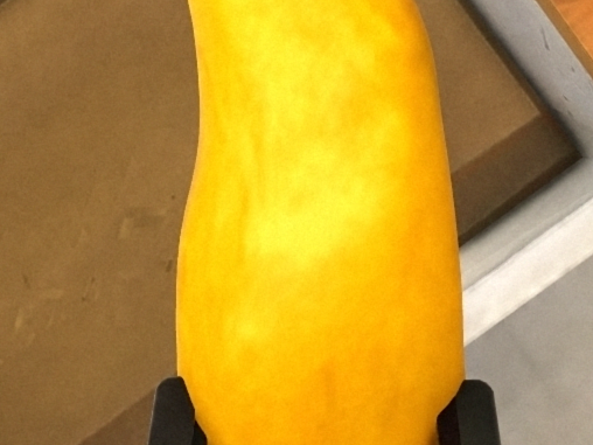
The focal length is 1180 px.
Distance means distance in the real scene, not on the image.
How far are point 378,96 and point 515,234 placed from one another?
7.81 inches

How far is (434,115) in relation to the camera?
13.7cm

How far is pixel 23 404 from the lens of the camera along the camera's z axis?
375 millimetres

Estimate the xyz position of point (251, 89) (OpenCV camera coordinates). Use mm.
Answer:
(-5, -15, 131)

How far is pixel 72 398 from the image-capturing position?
37.3cm

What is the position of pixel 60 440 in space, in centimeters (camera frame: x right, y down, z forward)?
(-7.4, 6.8, 37.3)

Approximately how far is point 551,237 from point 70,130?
16.1 centimetres

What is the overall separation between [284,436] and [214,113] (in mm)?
38

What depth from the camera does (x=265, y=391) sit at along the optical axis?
0.128 meters

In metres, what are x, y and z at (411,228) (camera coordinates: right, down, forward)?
(0.013, 0.001, 0.131)

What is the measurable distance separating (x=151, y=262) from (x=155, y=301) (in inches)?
0.49

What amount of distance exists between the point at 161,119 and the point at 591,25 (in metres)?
0.147

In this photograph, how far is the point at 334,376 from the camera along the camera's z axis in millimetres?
129

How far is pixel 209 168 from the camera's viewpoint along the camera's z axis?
0.139 m

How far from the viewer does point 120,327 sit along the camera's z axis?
37.2 centimetres

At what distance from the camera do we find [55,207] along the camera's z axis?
0.376 meters

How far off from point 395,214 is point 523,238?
7.27 inches

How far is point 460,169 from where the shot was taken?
0.363 metres
